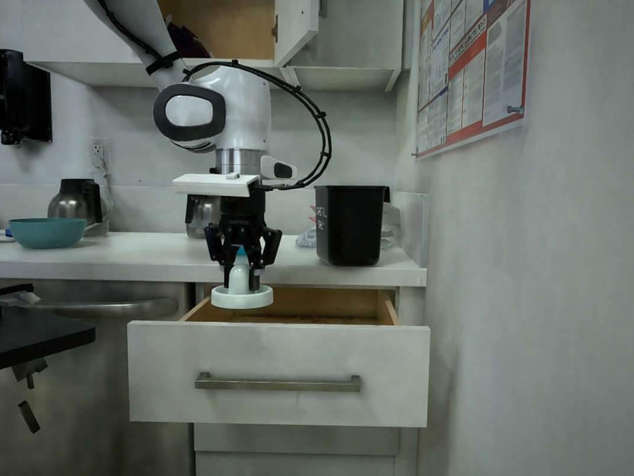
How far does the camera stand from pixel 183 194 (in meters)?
1.641

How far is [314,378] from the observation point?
730 millimetres

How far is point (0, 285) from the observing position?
3.470 ft

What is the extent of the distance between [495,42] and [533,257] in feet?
0.929

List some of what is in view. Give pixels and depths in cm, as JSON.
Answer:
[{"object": "teal bowl", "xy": [69, 231], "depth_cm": 122.0}, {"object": "cabinet door", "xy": [298, 17], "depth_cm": 105.0}, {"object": "round dish", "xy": [239, 287], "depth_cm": 80.3}, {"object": "black landfill bin", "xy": [347, 222], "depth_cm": 97.8}]

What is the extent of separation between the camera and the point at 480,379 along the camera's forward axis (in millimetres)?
620

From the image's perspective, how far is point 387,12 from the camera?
125.4cm

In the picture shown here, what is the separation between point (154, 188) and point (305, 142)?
0.521 m

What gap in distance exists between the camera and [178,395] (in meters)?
0.742

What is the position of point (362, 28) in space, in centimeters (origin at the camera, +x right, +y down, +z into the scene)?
(11.7, -54.0, 126.1)

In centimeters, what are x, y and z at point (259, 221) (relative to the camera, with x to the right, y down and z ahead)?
(-9.2, -2.6, 78.9)

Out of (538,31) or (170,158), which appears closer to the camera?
(538,31)

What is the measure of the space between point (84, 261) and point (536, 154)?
915mm

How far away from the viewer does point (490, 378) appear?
0.583 meters

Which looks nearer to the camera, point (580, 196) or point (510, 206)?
point (580, 196)

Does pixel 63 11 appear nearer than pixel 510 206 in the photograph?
No

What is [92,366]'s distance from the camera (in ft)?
3.521

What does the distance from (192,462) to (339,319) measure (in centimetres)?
46.5
